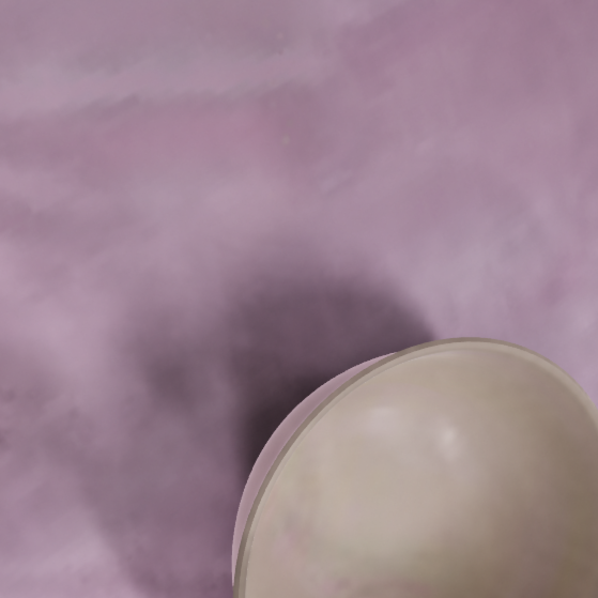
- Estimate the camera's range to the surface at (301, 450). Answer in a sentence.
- It's 241 millimetres away.
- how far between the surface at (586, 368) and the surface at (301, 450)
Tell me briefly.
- 117 millimetres or so.
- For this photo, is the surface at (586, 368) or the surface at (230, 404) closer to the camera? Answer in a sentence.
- The closer one is the surface at (230, 404).
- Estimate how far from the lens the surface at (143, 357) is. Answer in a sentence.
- The depth is 229 millimetres.
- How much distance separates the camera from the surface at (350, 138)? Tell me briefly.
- About 247 millimetres from the camera.
